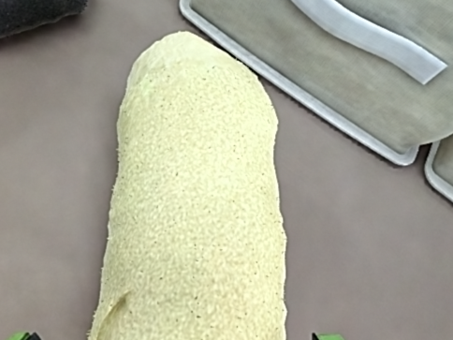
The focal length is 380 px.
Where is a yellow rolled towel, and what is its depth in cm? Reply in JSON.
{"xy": [197, 310], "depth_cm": 12.7}
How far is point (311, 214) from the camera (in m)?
0.250
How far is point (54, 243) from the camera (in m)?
0.202
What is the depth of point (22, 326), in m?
0.183
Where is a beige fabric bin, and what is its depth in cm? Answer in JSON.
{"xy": [440, 17], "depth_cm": 19.8}
